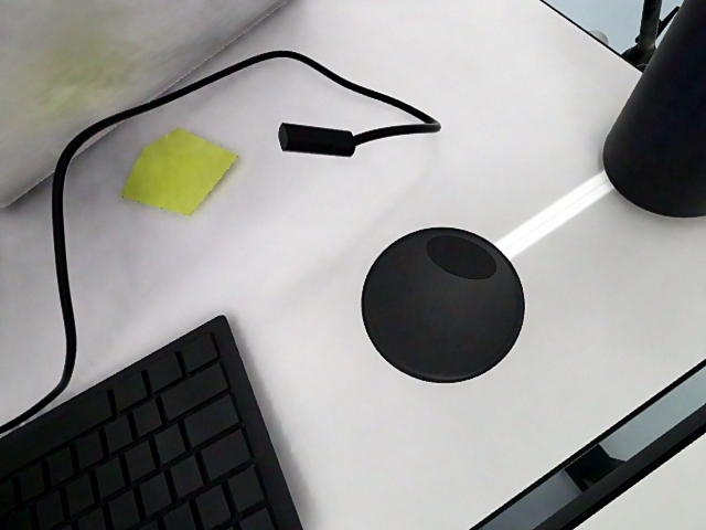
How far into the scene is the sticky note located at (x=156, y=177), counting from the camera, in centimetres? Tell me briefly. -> Maybe 31.0 centimetres.
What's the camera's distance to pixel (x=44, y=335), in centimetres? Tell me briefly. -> It's roughly 29.0 centimetres from the lens.
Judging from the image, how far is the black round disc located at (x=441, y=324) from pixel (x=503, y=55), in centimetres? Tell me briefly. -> approx 18.9 centimetres
